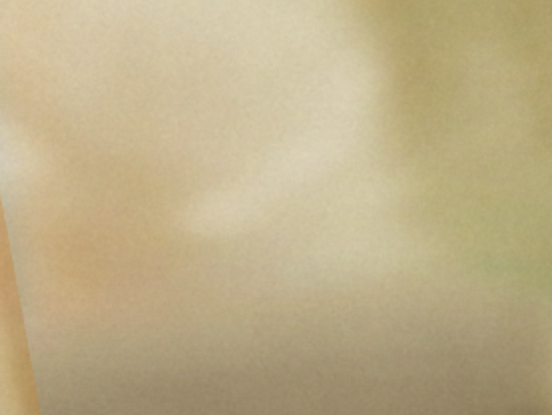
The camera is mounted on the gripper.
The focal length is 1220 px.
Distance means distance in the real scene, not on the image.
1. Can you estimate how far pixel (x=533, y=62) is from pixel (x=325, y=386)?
20 mm
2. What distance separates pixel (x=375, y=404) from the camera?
60 mm
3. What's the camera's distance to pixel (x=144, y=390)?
60 mm
